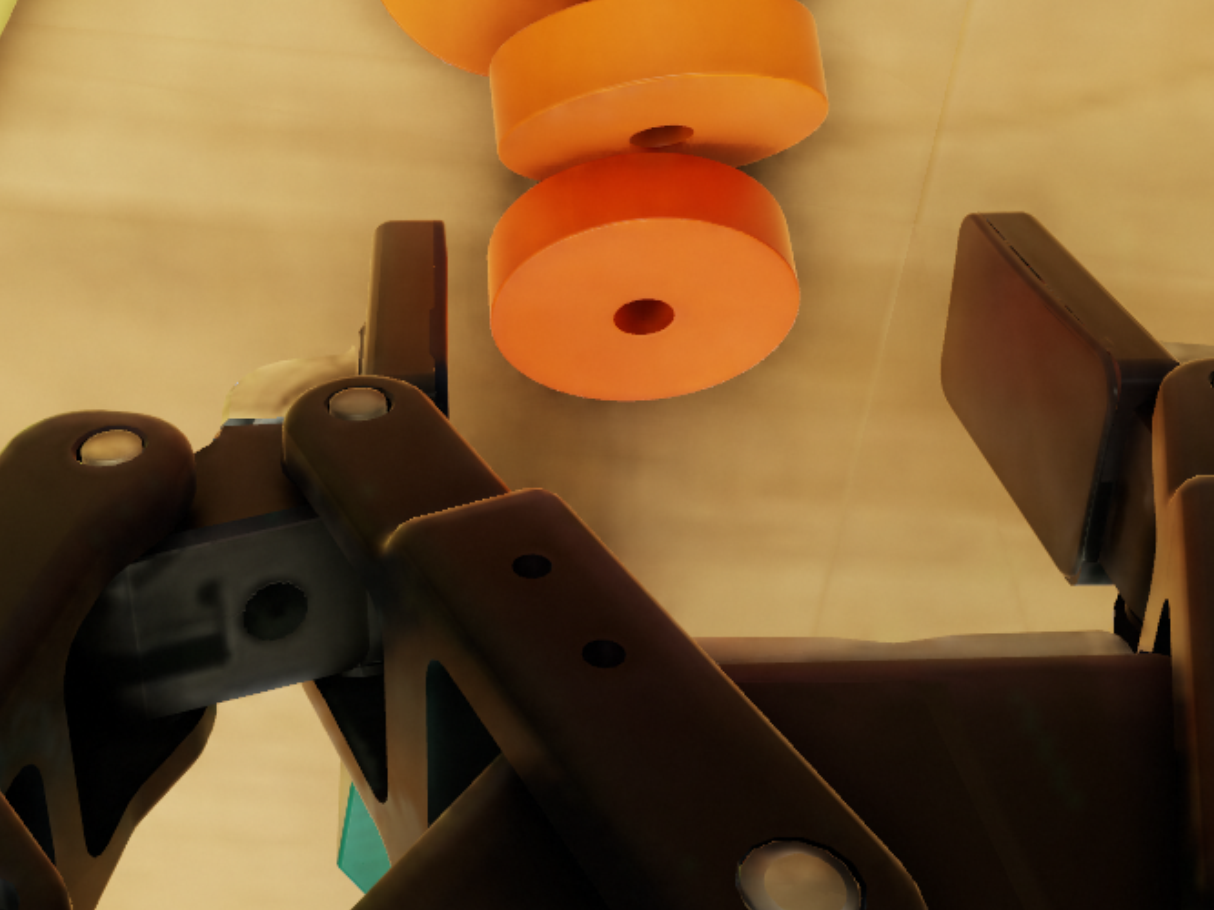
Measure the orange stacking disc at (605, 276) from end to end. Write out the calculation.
True size ≈ 3.5 cm
Edge pixels: (487, 276), (796, 276)
Size in pixels = 796 − 487 = 309 px
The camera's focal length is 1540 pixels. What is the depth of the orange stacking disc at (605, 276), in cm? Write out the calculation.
Depth = focal length × true size / size in pixels = 1540 × 3.5 / 309 = 17.4 cm
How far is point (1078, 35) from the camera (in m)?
0.189
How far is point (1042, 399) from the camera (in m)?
0.142
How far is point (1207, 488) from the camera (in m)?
0.100
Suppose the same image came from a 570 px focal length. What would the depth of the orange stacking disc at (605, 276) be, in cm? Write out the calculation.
Depth = focal length × true size / size in pixels = 570 × 3.5 / 309 = 6.5 cm
